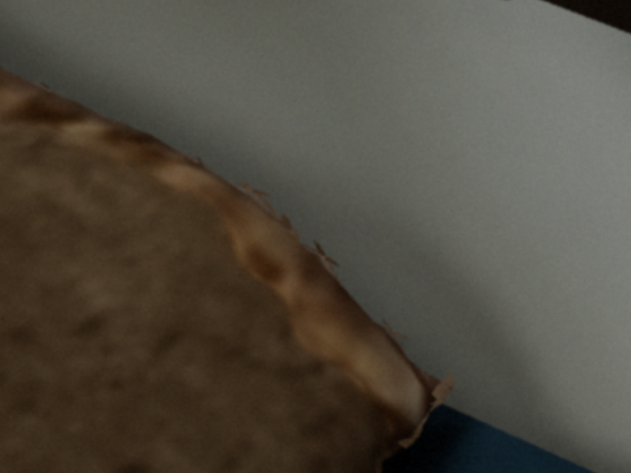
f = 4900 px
point 13,284 depth from viewpoint ... 57.8 centimeters.
camera range to point 372,400 ... 58.6 centimeters.
point-to-point distance point 170,357–point 372,400 ... 2.6 centimeters.
point 182,73 depth value ... 64.6 centimeters.
distance from camera to point 332,214 ... 63.3 centimeters.
Euclidean distance point 332,214 to point 13,284 ... 6.7 centimeters.
